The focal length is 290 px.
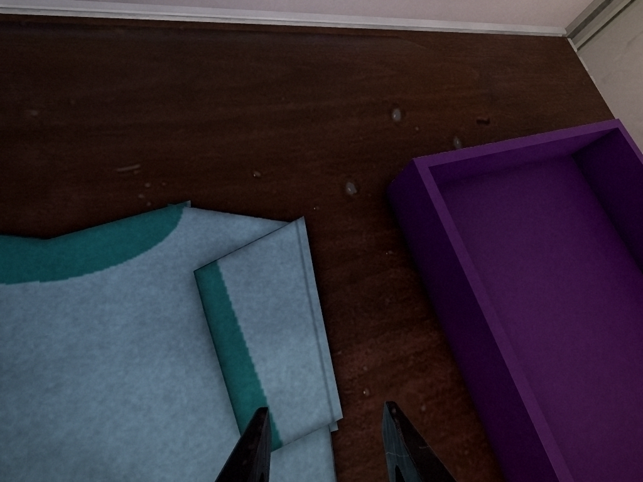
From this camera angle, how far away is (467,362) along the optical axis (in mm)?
184

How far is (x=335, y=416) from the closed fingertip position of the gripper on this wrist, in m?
0.084

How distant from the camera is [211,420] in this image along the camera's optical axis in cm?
15.2

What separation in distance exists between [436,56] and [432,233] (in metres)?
0.207

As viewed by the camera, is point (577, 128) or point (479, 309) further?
point (577, 128)

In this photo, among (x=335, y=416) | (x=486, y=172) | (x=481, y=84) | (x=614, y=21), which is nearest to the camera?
(x=335, y=416)

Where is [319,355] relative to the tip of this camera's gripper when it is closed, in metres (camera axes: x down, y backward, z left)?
(0.012, -0.080, 0.003)

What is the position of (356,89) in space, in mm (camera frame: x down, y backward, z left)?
(-130, -251, -30)

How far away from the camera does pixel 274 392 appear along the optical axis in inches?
6.24

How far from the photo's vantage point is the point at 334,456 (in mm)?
163

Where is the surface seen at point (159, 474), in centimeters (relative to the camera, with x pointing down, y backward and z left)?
(11.3, -14.1, 7.8)

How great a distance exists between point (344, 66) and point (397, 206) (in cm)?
13.9

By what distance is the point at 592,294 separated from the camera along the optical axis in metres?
0.232

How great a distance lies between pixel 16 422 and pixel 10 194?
0.122 metres

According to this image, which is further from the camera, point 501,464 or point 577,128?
point 577,128

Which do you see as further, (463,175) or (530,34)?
(530,34)

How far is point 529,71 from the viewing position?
312mm

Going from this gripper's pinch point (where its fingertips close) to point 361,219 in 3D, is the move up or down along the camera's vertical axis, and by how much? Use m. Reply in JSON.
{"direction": "up", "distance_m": 0.070}

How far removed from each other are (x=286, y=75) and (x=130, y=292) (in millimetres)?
197

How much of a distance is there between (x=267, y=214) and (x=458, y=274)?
12.7 cm

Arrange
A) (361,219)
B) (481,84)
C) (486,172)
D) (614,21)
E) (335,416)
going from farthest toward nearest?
(614,21), (481,84), (486,172), (361,219), (335,416)

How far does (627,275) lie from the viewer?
0.246 meters

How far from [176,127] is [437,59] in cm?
25.1

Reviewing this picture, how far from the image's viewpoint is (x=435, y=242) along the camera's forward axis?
0.185 meters

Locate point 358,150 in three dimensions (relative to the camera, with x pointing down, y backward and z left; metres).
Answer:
(-0.071, -0.232, -0.029)

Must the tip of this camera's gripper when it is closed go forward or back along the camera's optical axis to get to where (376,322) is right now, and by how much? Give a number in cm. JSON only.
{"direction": "forward", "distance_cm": 10.2}

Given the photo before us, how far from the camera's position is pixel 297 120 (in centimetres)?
22.8
